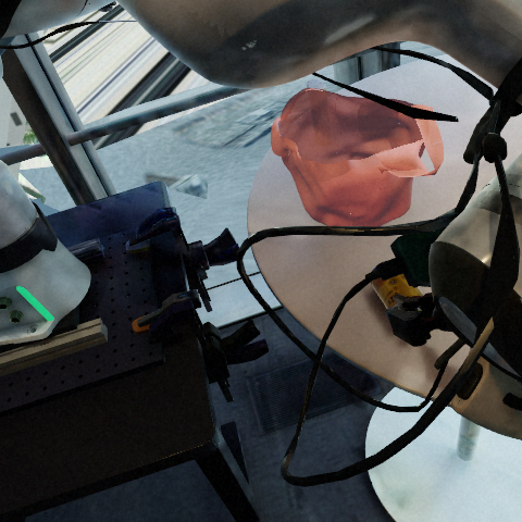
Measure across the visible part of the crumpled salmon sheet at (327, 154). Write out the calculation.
True size ~ 23.2 cm
Endpoints: (270, 136), (412, 183)
Size in the image = sqrt((412 - 270)**2 + (183 - 136)**2) = 150 px
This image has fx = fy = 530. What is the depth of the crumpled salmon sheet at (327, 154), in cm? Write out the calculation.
Distance = focal length * true size / size in the image = 530 * 23.2 / 150 = 82.0 cm
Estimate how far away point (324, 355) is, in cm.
194.4
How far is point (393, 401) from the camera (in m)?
1.757
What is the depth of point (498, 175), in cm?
26.9
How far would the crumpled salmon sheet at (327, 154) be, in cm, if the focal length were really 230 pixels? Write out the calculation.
Distance = focal length * true size / size in the image = 230 * 23.2 / 150 = 35.6 cm
